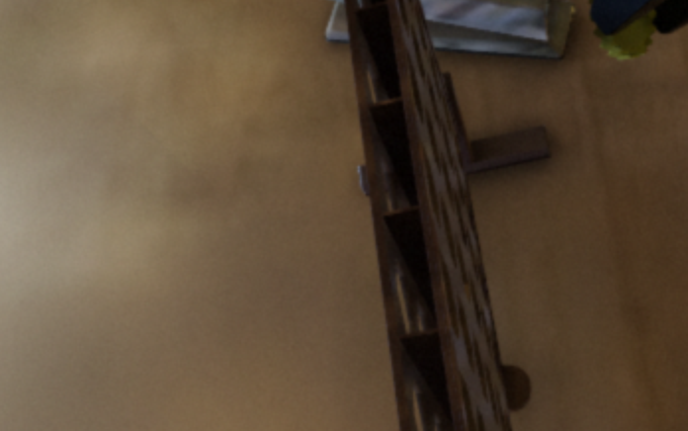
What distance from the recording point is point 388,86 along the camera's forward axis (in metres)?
0.328

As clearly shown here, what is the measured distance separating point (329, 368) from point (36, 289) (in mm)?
192

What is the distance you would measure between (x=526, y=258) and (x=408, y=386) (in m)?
0.277

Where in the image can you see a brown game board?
(416,147)

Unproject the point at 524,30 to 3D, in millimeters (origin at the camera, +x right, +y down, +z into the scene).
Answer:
(99, -101, 541)

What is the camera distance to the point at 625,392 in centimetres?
46.6

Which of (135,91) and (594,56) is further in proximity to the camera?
(135,91)

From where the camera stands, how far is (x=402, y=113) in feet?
0.922

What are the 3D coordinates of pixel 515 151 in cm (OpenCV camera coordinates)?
(9.0, -3.4, 52.2)

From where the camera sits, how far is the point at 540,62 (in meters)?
0.557

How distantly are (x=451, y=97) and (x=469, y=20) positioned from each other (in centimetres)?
9.5

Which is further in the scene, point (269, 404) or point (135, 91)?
point (135, 91)

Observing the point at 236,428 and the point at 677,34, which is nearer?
the point at 236,428

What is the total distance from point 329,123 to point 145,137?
0.119m

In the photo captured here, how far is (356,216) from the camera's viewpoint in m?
0.543

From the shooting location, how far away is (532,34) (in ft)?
1.775

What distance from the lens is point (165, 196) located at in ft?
1.909

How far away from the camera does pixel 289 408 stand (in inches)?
19.84
